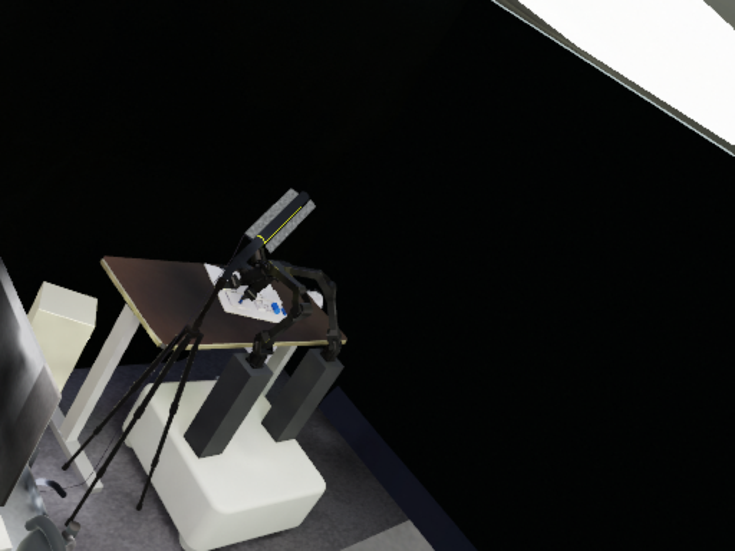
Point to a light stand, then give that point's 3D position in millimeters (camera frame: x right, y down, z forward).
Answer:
(277, 213), at (-375, -261, 3117)

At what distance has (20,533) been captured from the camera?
6.533 feet

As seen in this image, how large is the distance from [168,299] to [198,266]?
43.1 cm

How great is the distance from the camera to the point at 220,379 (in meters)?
3.273

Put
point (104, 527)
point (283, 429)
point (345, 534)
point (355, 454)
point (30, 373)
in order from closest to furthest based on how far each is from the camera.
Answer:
point (30, 373), point (104, 527), point (283, 429), point (345, 534), point (355, 454)

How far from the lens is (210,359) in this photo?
4.640 meters

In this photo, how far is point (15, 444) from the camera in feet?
6.466

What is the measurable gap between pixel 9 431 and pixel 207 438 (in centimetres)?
136.6

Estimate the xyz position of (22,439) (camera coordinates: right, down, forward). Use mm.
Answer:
(-901, 429, 1947)

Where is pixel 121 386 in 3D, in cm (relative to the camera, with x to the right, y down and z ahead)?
(-131.3, 59.3, 397.8)

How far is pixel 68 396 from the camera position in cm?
370.1

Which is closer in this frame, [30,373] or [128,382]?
[30,373]

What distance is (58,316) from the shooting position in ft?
9.442

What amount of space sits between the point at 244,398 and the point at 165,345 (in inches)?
17.56

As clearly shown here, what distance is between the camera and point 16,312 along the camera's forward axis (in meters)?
2.049

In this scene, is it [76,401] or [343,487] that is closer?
[76,401]

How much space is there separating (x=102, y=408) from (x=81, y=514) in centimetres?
69.9

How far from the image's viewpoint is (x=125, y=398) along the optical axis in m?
3.113
